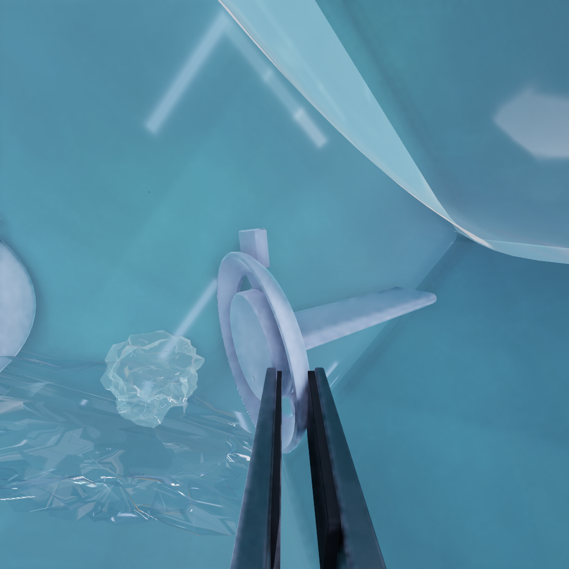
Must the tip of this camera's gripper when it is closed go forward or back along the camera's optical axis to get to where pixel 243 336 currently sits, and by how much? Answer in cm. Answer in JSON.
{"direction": "forward", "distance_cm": 4.3}

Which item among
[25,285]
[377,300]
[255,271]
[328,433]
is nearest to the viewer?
[328,433]

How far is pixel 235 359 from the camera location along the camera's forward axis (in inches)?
7.49

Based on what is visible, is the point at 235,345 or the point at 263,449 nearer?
the point at 263,449

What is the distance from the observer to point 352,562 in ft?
0.15

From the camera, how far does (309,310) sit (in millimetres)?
185

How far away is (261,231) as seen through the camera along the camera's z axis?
0.409ft

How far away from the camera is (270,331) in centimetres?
11.9

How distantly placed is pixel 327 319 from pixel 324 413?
0.09 metres

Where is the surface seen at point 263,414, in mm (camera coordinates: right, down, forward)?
(-7, 44, 79)

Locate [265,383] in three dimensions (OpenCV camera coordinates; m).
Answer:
(-0.007, 0.039, 0.093)

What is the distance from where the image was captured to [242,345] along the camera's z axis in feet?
0.51

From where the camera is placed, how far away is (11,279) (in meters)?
0.13

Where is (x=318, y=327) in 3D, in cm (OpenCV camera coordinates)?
(2.2, 2.8, 15.2)

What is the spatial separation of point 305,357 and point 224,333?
0.11 m

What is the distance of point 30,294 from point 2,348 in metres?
0.03

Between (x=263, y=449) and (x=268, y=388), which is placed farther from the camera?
(x=268, y=388)

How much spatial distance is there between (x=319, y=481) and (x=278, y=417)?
2.1 cm

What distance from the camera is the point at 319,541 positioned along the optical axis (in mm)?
67

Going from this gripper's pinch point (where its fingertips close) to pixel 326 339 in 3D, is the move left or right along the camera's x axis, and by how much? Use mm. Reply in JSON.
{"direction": "right", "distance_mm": 22}

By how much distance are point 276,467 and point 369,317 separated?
0.13m

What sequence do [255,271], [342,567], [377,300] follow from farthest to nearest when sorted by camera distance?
1. [377,300]
2. [255,271]
3. [342,567]

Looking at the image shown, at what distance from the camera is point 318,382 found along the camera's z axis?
9.4 centimetres

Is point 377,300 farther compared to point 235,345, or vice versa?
point 377,300

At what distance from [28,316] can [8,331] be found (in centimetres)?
1.1

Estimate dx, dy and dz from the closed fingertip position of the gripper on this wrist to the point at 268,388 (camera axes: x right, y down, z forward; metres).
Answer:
(-0.011, -0.010, -0.016)

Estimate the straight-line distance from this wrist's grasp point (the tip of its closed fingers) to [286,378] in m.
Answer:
0.02
